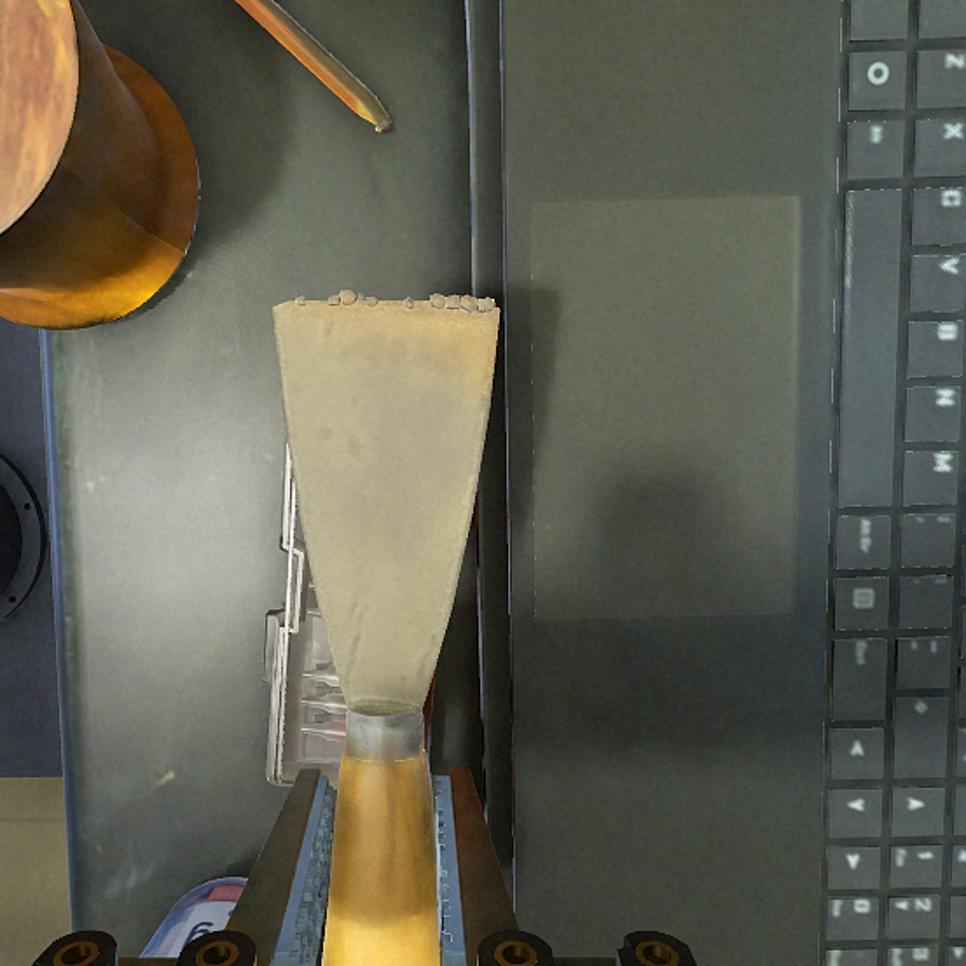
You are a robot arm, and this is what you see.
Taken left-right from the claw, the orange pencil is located 39 millimetres to the left.
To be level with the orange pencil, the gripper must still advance 97 millimetres.
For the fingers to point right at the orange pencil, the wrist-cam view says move up.
